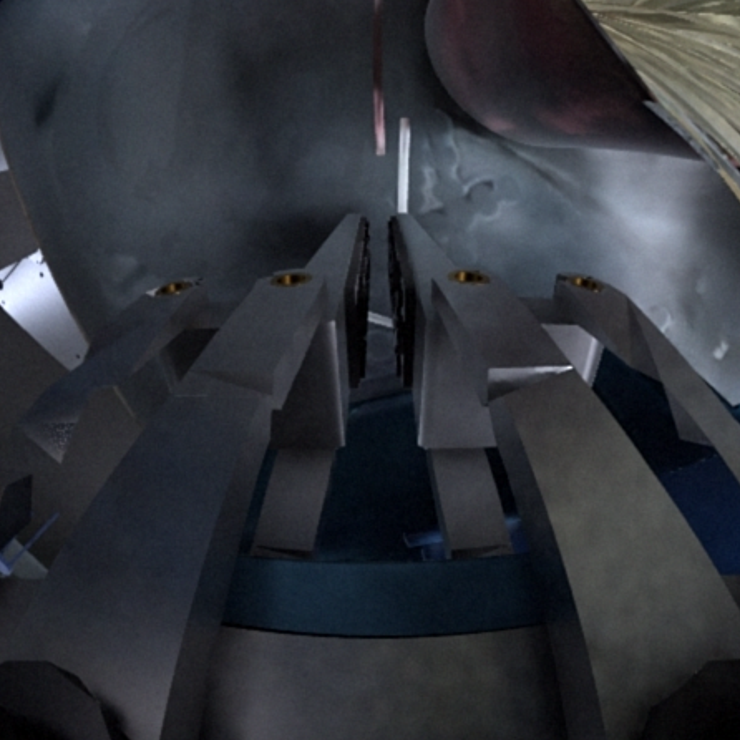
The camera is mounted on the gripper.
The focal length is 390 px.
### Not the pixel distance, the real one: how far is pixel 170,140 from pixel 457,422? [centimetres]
Around 16 cm.

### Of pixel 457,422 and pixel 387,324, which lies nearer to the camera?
Looks like pixel 457,422.

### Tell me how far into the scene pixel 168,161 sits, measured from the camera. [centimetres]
Close to 13 cm.

